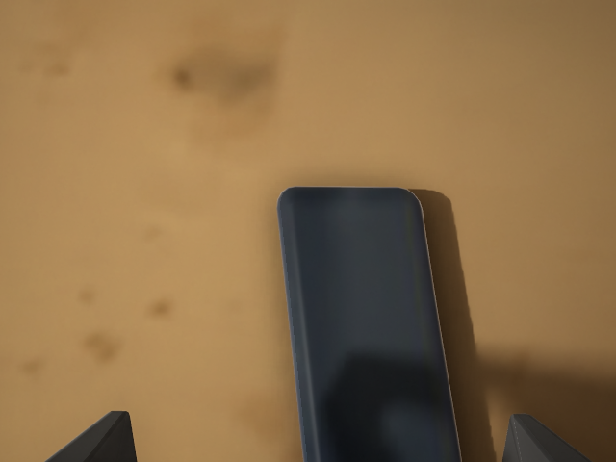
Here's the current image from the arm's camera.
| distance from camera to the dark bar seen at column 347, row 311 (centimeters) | 15.7 |
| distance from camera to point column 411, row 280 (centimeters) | 15.8 |
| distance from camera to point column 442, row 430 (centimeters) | 15.1 |
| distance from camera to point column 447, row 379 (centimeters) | 15.5 |
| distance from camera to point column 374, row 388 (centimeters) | 15.3 |
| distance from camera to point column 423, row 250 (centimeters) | 16.0 |
